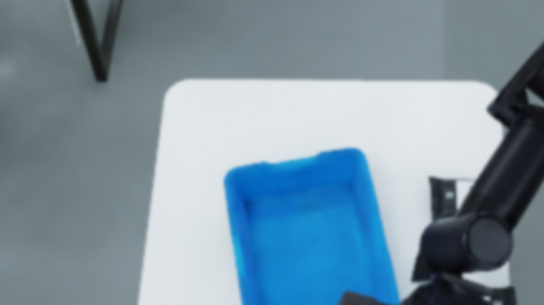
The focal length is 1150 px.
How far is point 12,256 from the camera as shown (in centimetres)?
278.7

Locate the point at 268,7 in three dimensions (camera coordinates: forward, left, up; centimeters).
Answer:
(313.6, 0.9, 39.1)

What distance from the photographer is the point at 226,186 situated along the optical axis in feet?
6.197

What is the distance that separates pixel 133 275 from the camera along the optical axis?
2737mm

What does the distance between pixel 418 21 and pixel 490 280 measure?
52.96 inches

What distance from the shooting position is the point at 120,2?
10.341ft

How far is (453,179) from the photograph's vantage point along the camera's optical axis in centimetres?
192.5

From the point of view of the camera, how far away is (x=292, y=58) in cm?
304.1

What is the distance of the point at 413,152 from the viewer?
6.524 ft

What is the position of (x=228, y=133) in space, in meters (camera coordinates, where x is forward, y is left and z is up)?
(2.036, 0.077, 0.033)

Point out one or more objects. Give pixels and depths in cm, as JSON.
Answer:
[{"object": "blue bin", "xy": [287, 209], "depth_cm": 194.4}]

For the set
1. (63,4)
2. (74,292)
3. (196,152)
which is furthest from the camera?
(63,4)

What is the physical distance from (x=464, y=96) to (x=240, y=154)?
409 mm

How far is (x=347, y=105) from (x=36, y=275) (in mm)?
1062

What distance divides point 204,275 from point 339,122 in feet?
1.216

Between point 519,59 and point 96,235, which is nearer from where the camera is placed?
point 96,235

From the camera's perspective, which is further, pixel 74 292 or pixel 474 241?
pixel 74 292

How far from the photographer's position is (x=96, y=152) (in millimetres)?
2929
